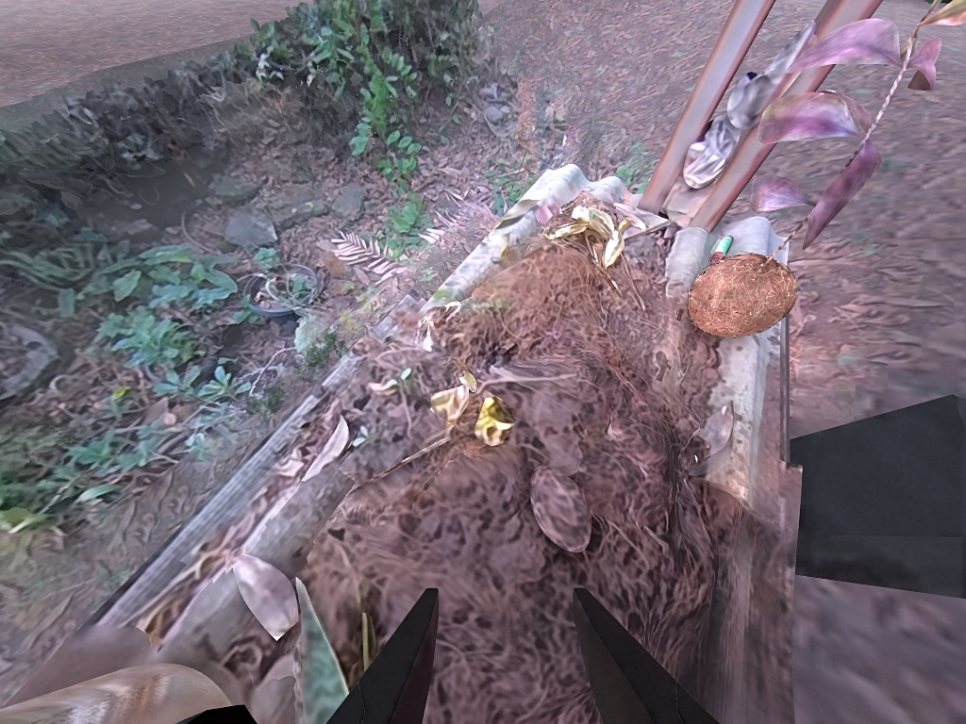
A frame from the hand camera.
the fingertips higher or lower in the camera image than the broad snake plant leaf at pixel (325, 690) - Higher
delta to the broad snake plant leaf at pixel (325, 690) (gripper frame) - 9.5 cm to the left; 10.3 cm down; 5.4 cm forward
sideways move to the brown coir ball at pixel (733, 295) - 22.7 cm to the right
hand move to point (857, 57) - 22.3 cm to the right; 26.5 cm up; 9.5 cm forward
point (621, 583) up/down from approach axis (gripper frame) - 4.2 cm down
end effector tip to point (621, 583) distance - 9.7 cm
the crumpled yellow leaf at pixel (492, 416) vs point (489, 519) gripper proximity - Point (489, 519)
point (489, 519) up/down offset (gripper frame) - 1.7 cm down
